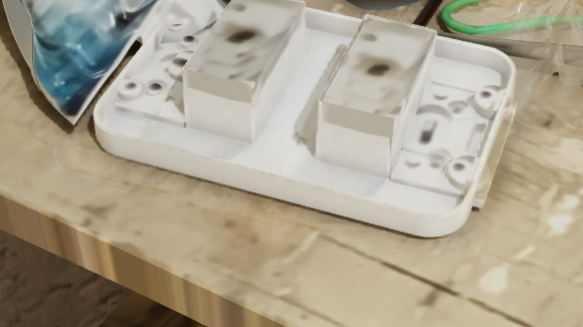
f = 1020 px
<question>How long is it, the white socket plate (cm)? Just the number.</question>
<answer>12.5</answer>
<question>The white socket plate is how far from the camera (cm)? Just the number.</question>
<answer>30.2</answer>
